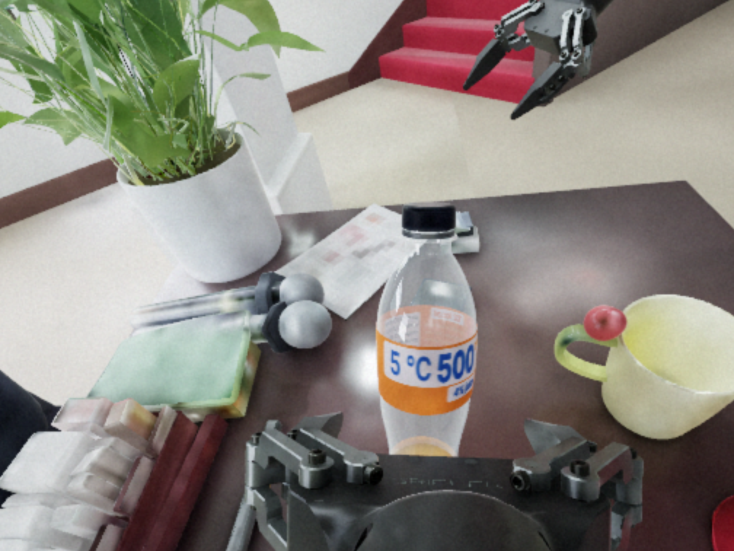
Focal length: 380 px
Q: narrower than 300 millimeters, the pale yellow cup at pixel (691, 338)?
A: Yes.
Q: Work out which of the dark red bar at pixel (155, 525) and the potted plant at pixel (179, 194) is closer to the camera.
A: The dark red bar.
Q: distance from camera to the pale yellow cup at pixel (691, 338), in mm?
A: Approx. 327 millimeters.
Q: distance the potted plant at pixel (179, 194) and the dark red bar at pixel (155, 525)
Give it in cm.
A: Approx. 34.0 centimeters.
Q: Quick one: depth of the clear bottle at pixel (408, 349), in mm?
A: Approx. 211 millimeters.
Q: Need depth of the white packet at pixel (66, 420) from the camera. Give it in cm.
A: Approx. 32.5 centimeters.
